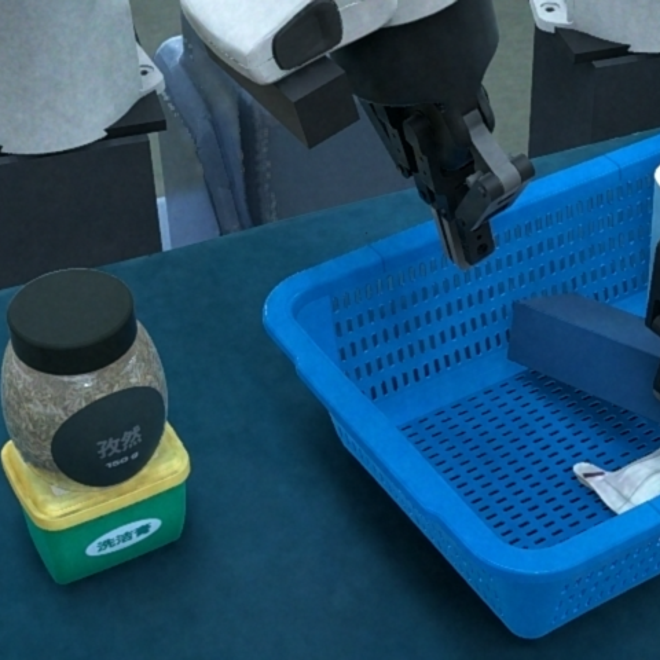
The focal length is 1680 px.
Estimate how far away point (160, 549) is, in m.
0.944
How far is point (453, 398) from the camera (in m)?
1.032
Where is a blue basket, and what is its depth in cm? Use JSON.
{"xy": [425, 498], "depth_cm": 82.5}
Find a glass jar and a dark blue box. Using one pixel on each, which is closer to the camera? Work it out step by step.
Glass jar: at (72, 436), depth ≈ 83.5 cm
Dark blue box: at (547, 340), depth ≈ 100.3 cm
Depths: 83.5 < 100.3
Closer to the camera: glass jar
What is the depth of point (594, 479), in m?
0.961
